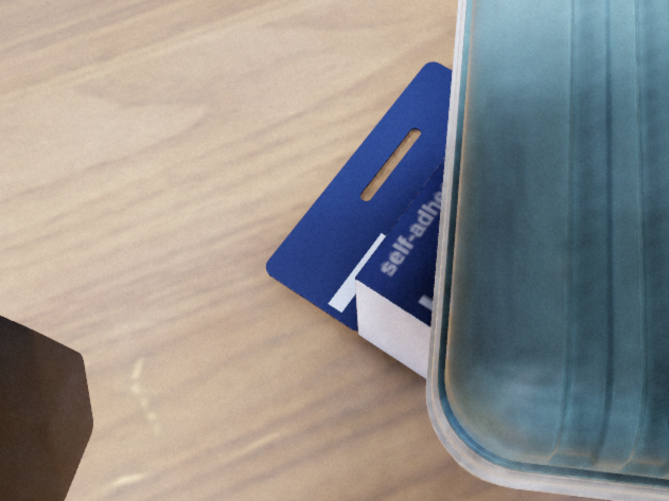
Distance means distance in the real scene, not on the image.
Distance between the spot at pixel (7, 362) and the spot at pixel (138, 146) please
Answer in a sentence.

My estimate is 156 mm.

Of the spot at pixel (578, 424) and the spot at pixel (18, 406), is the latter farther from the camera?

No.

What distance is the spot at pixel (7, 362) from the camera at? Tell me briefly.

83 mm.

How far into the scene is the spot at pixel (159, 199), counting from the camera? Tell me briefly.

Around 225 mm.

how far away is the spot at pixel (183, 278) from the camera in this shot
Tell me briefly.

Approximately 215 mm.

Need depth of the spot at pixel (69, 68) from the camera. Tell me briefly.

Close to 245 mm.

